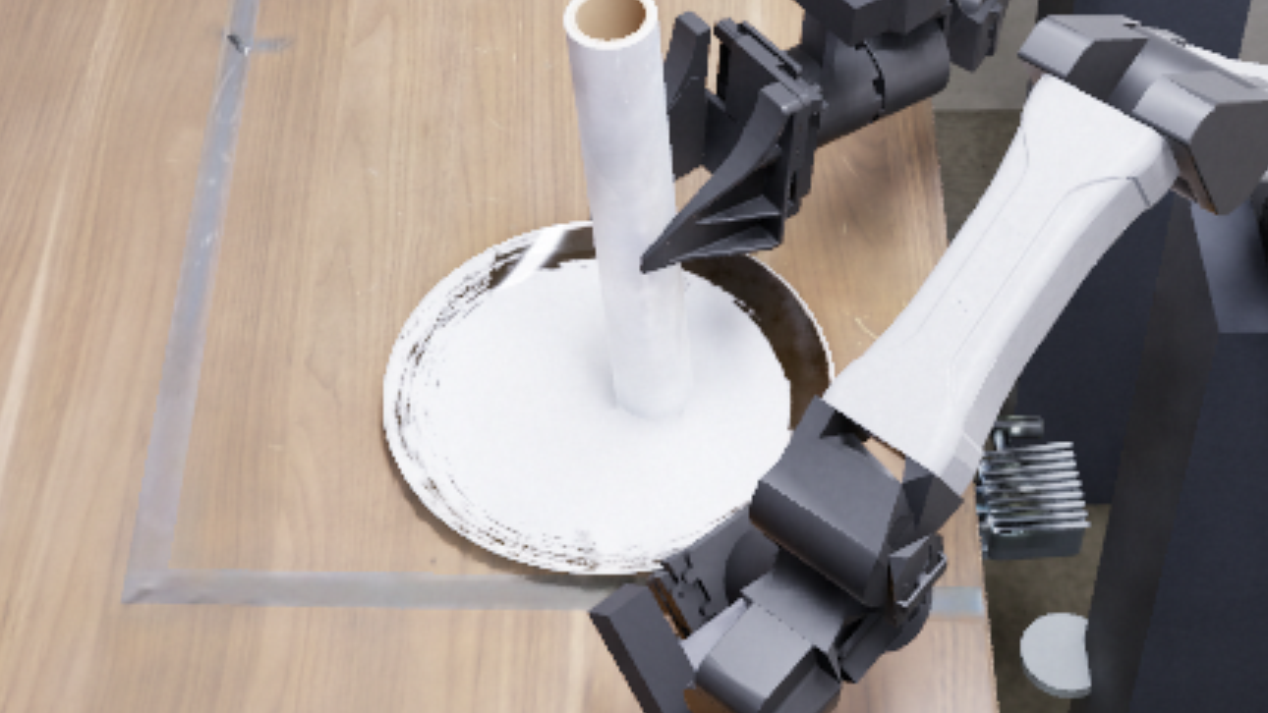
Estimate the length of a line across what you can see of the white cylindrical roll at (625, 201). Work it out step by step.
True span ~ 4.5 cm
Opposite edges: (590, 206), (675, 196)
Span in the image = sqrt((675 - 590)**2 + (206 - 196)**2) = 86 px
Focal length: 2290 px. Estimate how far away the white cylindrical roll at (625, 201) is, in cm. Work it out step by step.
Depth = focal length * true span / span in the image = 2290 * 4.5 / 86 = 119.8 cm
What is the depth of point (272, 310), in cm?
140.6
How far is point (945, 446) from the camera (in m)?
0.993
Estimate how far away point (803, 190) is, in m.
1.236
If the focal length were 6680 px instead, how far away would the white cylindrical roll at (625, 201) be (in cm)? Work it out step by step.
Depth = focal length * true span / span in the image = 6680 * 4.5 / 86 = 349.5 cm
